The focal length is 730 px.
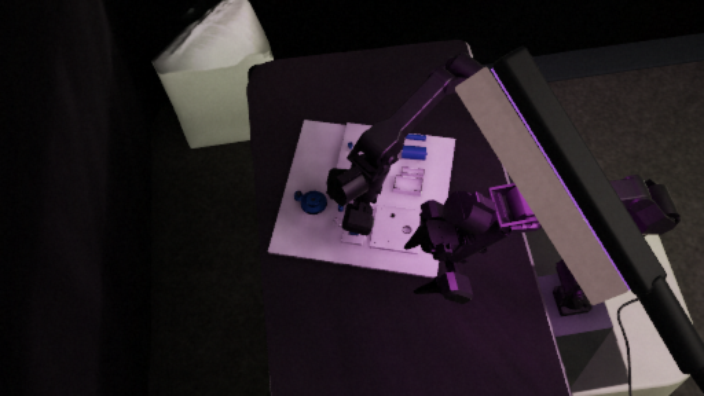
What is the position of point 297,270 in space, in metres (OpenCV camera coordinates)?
(-0.121, 0.161, 1.632)

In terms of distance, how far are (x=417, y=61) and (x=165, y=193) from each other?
125.0 cm

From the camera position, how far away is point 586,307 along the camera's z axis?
1475 mm

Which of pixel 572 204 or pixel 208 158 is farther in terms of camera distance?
pixel 208 158

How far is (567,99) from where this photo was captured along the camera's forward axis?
2.946 metres

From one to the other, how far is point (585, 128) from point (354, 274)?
160.4cm

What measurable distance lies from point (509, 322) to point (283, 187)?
23.98 inches

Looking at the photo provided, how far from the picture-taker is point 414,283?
160.4 cm

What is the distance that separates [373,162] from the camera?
1.473 m

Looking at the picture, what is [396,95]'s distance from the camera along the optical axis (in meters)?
1.891

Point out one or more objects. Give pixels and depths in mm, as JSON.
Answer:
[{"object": "large blue gear", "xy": [322, 202], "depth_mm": 1704}, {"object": "light stand", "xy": [616, 242], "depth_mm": 967}, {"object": "large blue cylinder", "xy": [417, 154], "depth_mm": 1747}]

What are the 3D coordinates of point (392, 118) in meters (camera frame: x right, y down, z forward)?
(0.079, -0.155, 1.430)

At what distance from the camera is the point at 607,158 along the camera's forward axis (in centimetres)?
278.6

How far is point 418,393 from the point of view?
4.836 ft

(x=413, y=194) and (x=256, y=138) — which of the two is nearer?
(x=413, y=194)

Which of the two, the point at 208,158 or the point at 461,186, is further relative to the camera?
the point at 208,158

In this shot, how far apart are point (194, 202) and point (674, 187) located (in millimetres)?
1787

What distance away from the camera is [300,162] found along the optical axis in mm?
1779
